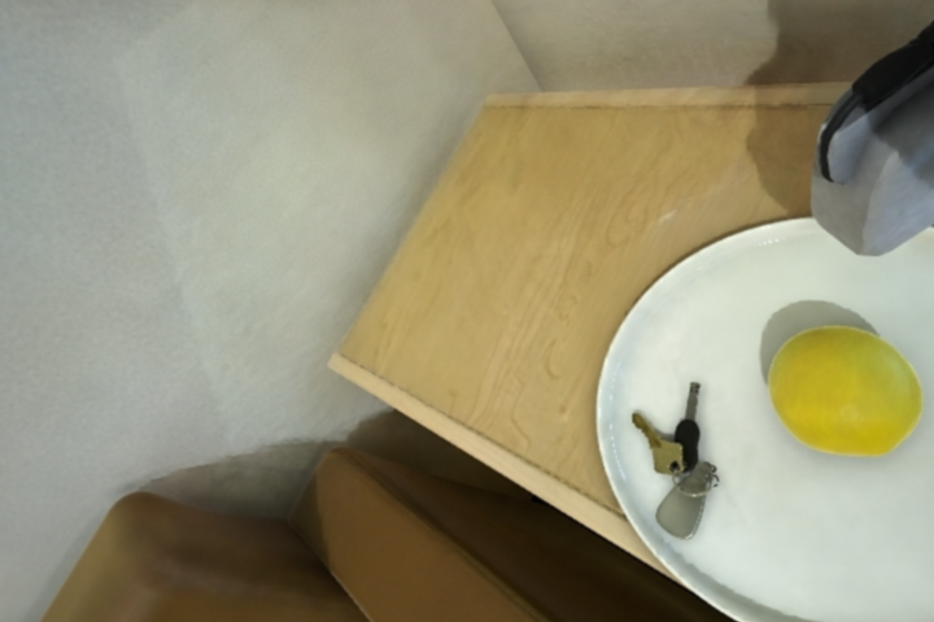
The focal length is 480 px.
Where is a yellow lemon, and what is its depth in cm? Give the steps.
Position in the image: (866, 387)
Edge pixels: (845, 326), (845, 454)
Size in pixels = 454 - 326 = 128 px
Physical size: about 7.0 cm
Distance = focal length * physical size / size in pixels = 480 * 7.0 / 128 = 26.2 cm
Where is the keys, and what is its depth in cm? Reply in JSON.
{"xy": [683, 515], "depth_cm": 31.1}
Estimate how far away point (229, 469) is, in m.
0.533
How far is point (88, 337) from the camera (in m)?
0.411
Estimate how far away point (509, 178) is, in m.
0.547
